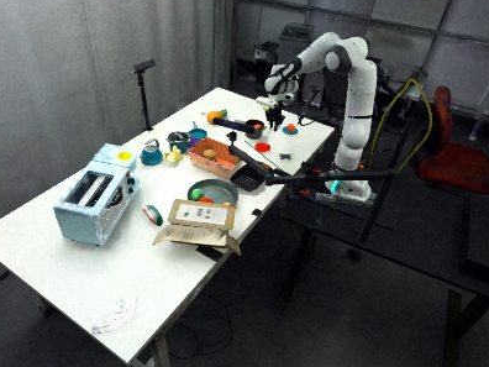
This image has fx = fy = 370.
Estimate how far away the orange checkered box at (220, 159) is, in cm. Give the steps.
Actual size ≈ 27.2 cm
Edges: (192, 148), (239, 167)
Size in pixels = √((239 - 192)² + (167 - 148)²) = 51 px
Depth = focal length · actual size / size in pixels = 370 · 27.2 / 51 = 197.3 cm
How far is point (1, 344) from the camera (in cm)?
200.4
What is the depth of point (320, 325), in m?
2.18
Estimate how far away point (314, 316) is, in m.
2.22
